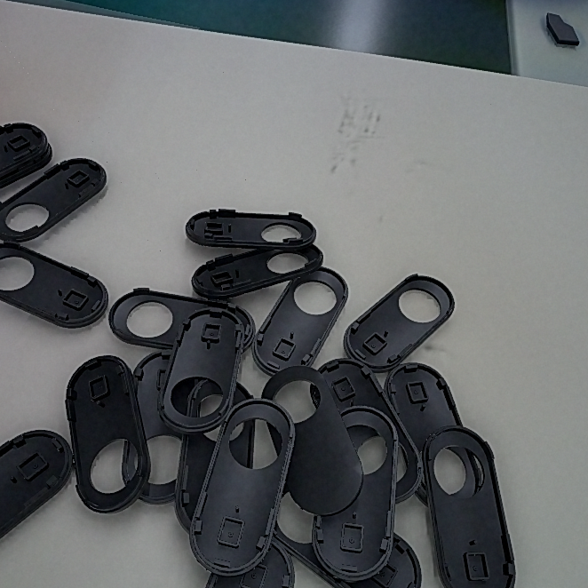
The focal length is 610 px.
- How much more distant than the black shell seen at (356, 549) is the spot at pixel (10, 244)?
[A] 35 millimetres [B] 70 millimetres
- A
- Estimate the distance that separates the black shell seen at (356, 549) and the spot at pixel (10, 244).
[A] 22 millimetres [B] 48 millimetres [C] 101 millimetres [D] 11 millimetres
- C
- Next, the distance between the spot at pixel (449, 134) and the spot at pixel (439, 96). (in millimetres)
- 20 millimetres
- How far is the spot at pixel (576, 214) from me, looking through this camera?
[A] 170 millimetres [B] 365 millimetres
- A
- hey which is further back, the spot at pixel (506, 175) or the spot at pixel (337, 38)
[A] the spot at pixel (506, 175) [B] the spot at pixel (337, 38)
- B
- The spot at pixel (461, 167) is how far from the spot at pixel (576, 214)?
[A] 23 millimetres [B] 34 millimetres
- B
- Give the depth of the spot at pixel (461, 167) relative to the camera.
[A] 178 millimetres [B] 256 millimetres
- A
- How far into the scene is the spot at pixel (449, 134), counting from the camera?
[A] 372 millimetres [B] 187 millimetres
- B
